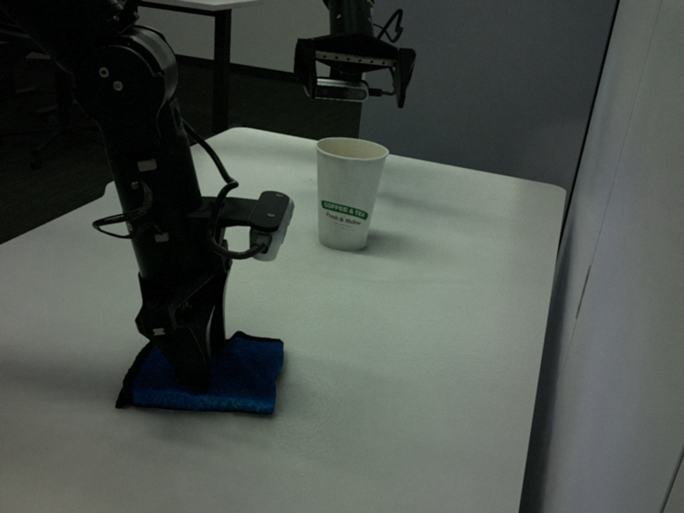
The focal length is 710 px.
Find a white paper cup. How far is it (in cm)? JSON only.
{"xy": [346, 198], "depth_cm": 80.7}
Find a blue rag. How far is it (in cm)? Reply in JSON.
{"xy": [158, 387], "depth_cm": 53.8}
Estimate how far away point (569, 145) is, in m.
1.380
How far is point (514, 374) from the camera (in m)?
0.632
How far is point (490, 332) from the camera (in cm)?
69.7
